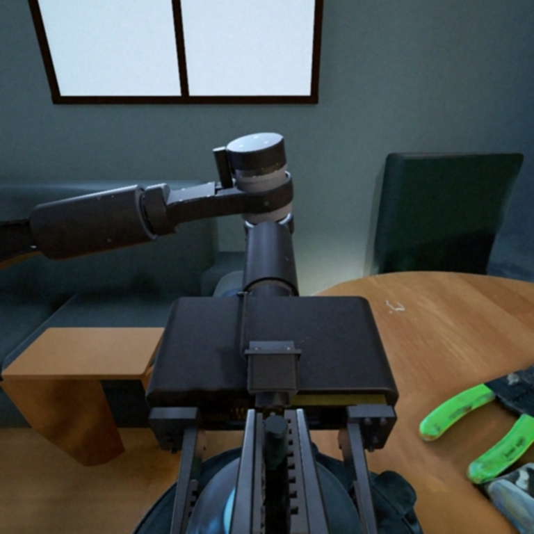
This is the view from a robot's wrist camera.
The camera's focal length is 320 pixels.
How far forward of the tool tip is the green handled wire stripper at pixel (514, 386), along the tool axis? Use cm. Answer in JSON.
=> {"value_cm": 17.6}
how far left-right is the green handled wire stripper relative to the hand
Use cm. Answer in JSON. Count right as positive.
=> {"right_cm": 25.5}
